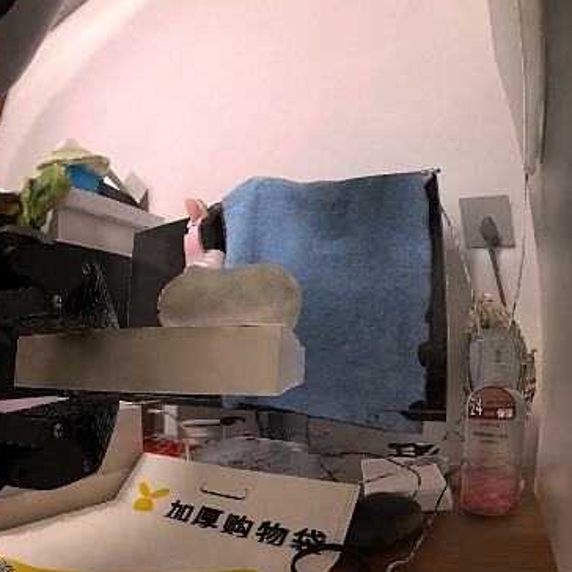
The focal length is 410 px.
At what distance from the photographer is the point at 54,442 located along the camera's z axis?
0.112m

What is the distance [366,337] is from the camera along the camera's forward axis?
548 millimetres

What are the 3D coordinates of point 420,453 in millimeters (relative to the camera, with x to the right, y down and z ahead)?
(180, 213, 492)

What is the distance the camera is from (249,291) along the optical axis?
7.19 inches

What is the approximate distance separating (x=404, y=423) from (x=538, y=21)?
1.525ft

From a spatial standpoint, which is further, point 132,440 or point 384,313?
point 384,313

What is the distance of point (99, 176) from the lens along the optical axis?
821 mm

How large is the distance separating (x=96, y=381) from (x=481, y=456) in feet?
1.233

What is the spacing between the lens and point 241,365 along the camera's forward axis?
5.71 inches

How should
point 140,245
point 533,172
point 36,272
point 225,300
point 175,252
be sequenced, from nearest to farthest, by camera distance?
point 36,272, point 225,300, point 533,172, point 175,252, point 140,245

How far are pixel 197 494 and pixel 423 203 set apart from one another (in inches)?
18.23

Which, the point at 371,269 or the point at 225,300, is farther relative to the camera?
the point at 371,269

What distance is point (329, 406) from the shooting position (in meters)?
0.549

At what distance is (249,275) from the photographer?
187 millimetres

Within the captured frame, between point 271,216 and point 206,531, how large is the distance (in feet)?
1.472

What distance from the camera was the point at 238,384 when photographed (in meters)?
0.144

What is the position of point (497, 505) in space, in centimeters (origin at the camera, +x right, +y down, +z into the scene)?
(22.4, 21.3, 34.4)
